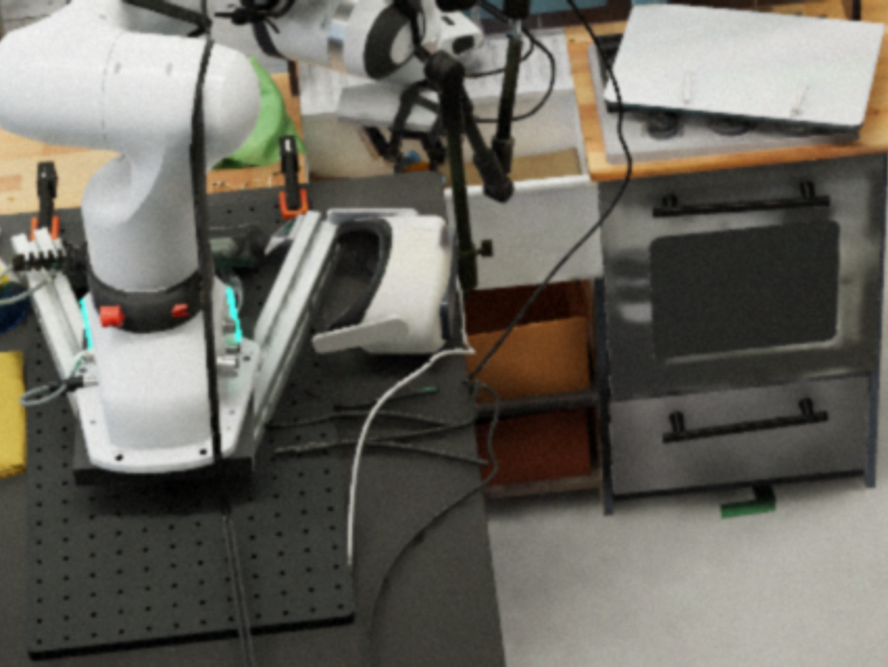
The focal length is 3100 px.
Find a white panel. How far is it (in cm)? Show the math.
Position in the image: (695, 78)
Edge pixels: (617, 52), (872, 77)
Span in pixels = √((872 − 617)² + (77 − 52)²) = 256 px
Physical span ≈ 29.9 cm
Depth = focal length × physical span / span in pixels = 3100 × 29.9 / 256 = 362.1 cm
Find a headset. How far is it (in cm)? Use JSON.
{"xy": [392, 324], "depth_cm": 305.4}
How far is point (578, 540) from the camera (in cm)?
392.0
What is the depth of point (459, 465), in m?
3.002
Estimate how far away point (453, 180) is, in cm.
316.4
